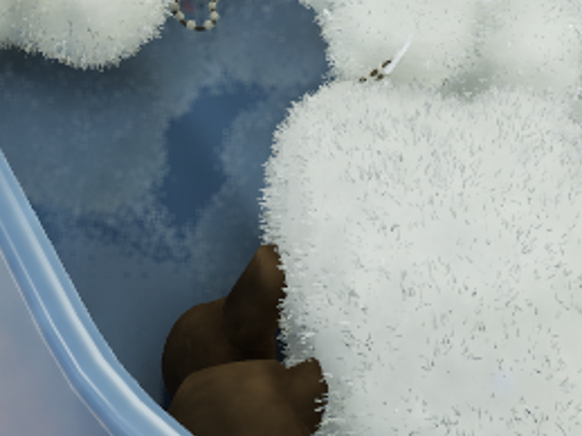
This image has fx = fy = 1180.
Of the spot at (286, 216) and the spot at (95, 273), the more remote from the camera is the spot at (95, 273).
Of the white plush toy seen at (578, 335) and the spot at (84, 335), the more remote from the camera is the white plush toy seen at (578, 335).
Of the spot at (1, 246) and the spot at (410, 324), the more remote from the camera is the spot at (410, 324).
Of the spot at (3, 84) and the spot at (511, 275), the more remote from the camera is the spot at (3, 84).
